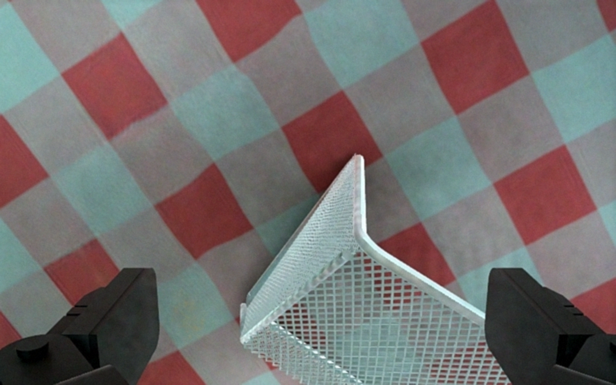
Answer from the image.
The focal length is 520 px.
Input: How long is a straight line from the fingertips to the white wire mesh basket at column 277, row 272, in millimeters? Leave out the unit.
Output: 140
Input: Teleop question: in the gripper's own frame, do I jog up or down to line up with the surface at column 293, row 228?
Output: down
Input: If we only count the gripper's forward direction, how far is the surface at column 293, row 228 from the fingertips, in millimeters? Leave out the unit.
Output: 143
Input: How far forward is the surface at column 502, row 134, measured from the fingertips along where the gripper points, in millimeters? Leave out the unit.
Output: 132
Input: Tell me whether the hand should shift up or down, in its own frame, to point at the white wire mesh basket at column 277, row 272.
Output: down
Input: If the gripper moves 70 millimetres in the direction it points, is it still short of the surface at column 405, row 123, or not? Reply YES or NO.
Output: YES.
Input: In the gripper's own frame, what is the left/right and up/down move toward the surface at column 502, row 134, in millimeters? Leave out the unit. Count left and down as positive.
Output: [-95, -27]
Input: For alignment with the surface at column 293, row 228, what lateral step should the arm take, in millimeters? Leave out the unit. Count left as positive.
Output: 12
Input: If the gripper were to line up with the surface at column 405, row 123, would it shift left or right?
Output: right
